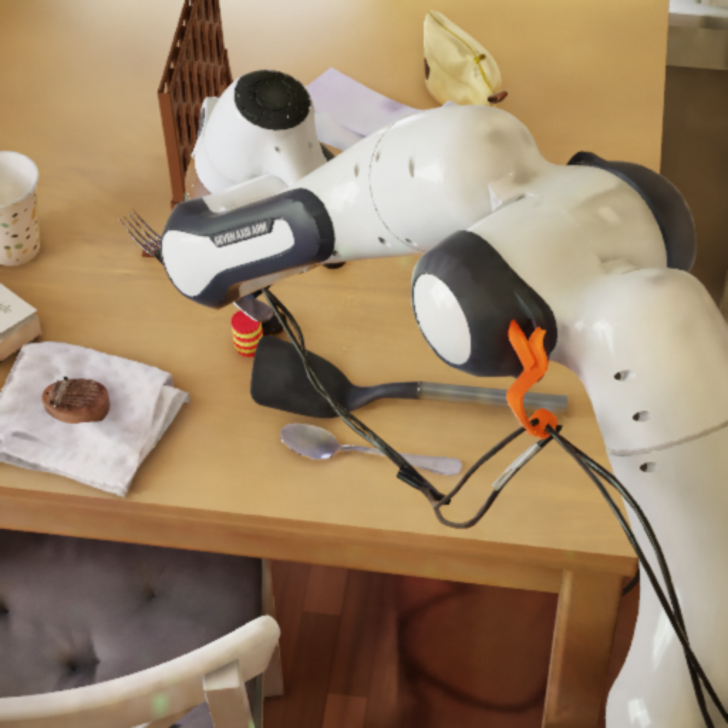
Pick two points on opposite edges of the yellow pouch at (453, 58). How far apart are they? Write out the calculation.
True size ~ 8.3 cm
Endpoints: (425, 58), (491, 58)
Apparent size = 491 - 425 = 66 px
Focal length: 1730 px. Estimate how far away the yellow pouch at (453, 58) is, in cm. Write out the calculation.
Depth = focal length * true size / apparent size = 1730 * 8.3 / 66 = 217.6 cm
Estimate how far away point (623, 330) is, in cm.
113.4
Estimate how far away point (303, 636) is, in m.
2.525
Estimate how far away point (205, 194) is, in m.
1.625
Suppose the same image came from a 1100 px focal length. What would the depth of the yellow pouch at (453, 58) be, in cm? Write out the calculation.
Depth = focal length * true size / apparent size = 1100 * 8.3 / 66 = 138.3 cm
